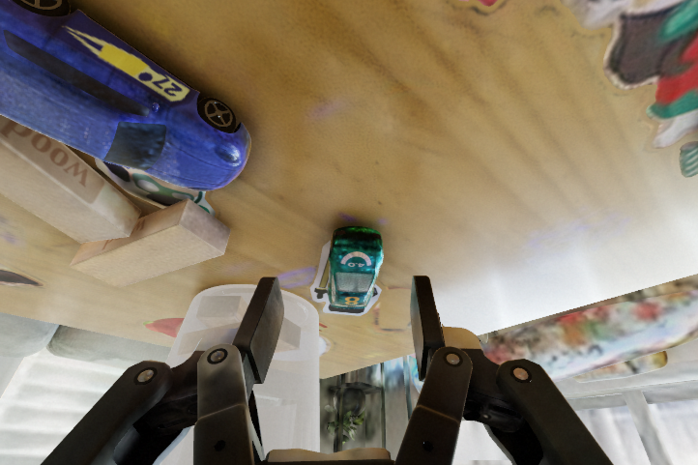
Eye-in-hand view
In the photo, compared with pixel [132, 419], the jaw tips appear higher.
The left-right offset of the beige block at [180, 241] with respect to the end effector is 7.1 centimetres left.
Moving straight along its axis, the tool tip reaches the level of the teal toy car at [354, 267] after 1.6 centimetres.
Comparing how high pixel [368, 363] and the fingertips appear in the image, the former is lower.
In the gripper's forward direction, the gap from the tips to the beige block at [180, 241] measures 0.7 centimetres.
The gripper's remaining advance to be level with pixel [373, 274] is 1.9 centimetres.
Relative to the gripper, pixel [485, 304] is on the right.
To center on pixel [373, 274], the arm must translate right.
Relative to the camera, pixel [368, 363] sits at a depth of 35.3 centimetres.
